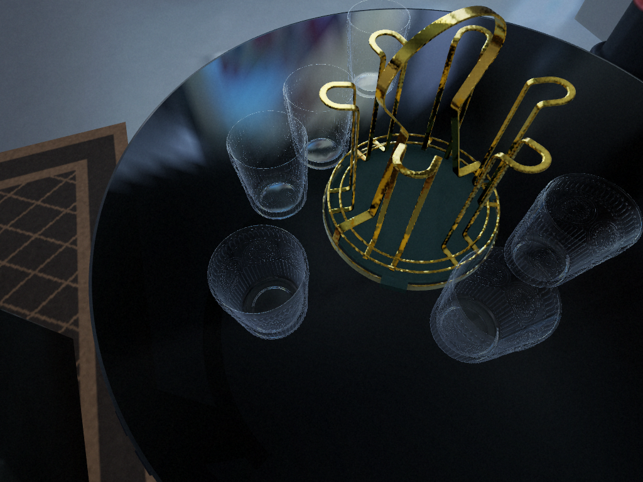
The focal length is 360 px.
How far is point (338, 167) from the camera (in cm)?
43.7
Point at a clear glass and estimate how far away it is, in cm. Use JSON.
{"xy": [260, 292], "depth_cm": 36.5}
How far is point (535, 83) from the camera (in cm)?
28.0
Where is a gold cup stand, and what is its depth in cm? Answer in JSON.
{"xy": [409, 214], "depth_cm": 41.3}
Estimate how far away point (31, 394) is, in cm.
58.4
